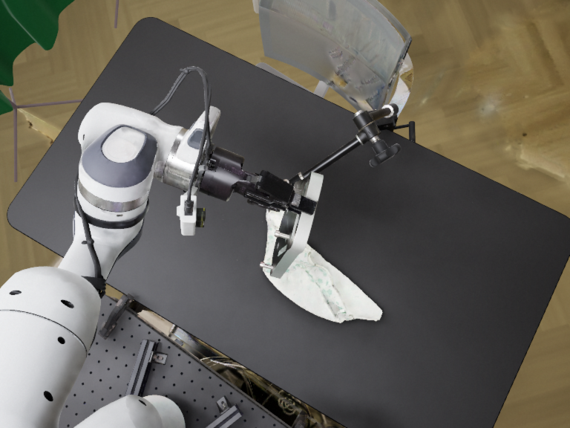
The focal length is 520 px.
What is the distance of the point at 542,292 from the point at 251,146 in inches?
31.13

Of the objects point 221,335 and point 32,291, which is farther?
point 221,335

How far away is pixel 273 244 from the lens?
4.173 feet

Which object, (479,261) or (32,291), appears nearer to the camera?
(32,291)

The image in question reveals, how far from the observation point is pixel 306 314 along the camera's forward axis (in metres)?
1.231

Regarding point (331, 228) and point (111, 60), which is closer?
point (331, 228)

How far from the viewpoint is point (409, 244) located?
1.259 m

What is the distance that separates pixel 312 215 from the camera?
0.789 m

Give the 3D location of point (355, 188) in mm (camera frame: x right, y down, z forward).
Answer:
(176, -64, 1302)

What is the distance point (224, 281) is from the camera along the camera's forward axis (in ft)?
4.140

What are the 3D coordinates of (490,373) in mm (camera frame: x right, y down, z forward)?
(466, 362, 1175)

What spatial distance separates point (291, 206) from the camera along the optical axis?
782mm

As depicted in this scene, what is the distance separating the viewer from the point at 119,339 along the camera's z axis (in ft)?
4.025

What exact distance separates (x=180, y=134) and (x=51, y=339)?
0.360 metres

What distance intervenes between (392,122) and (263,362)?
0.667m

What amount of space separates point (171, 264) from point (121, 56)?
1.993 ft

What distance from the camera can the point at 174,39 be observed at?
1.438 m
